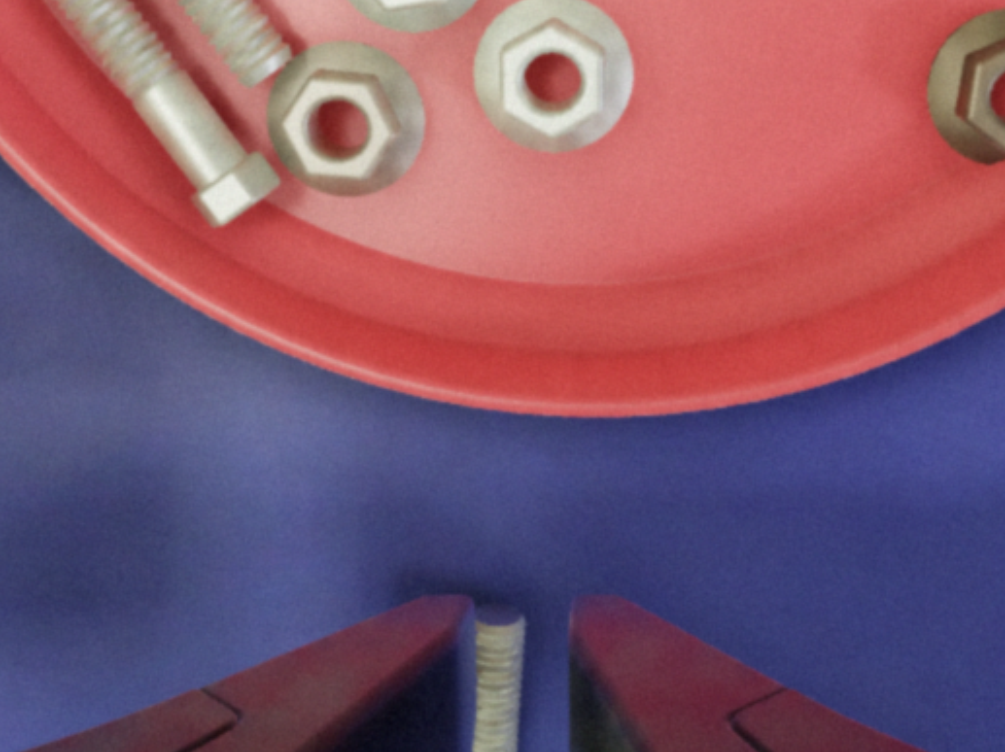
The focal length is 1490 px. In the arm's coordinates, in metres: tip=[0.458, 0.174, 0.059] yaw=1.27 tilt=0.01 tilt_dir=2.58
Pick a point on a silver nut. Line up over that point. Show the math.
Silver nut: at (508, 86)
Spot straight below the gripper: (536, 498)
Error right in the image: about -0.002 m
Error up in the image: about 0.042 m
Image right, in the arm's axes = (cos(yaw), sin(yaw)) = (cos(1.27), sin(1.27)) = (0.296, 0.955)
Image up, in the arm's axes = (-sin(yaw), cos(yaw)) = (-0.955, 0.296)
Move = error right * image right + error up * image up = -0.002 * (0.296, 0.955) + 0.042 * (-0.955, 0.296) = (-0.041, 0.011) m
New position = tip + move = (0.458, 0.174) + (-0.041, 0.011) = (0.417, 0.185) m
Distance to move = sqrt((-0.041)^2 + 0.011^2) = 0.042 m
Lined up before moving (within 0.02 m)? 0.042 >= 0.02, so no
